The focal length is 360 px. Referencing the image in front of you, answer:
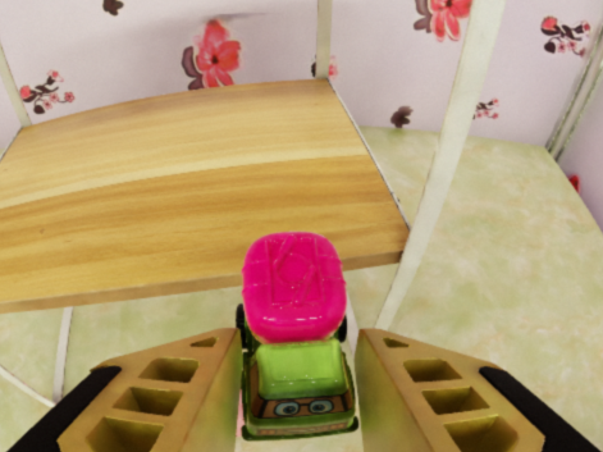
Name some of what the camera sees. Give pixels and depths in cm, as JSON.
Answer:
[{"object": "toy truck", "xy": [278, 360], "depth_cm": 7.3}, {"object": "wooden shelf", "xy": [237, 169], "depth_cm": 20.9}]

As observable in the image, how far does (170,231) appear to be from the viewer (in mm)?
175

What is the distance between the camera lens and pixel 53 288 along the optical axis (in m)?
0.148

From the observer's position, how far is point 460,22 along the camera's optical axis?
16.43 inches

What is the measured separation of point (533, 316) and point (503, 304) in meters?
0.039

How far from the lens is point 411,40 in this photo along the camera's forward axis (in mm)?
444

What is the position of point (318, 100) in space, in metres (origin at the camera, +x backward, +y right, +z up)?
(-0.272, 0.013, 0.099)

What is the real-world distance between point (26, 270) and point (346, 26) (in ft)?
1.491

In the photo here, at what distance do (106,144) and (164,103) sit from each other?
6.3 cm

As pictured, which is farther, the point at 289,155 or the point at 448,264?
the point at 448,264

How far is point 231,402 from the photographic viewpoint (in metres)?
0.076

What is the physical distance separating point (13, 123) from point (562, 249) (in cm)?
90.6

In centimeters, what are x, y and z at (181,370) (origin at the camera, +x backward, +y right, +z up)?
(-7.0, -2.6, -3.1)

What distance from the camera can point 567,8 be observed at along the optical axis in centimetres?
37.0

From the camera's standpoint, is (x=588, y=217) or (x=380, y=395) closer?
(x=380, y=395)

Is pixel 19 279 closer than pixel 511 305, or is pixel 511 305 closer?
pixel 19 279

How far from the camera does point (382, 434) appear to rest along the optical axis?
64 millimetres

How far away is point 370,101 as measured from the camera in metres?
0.519
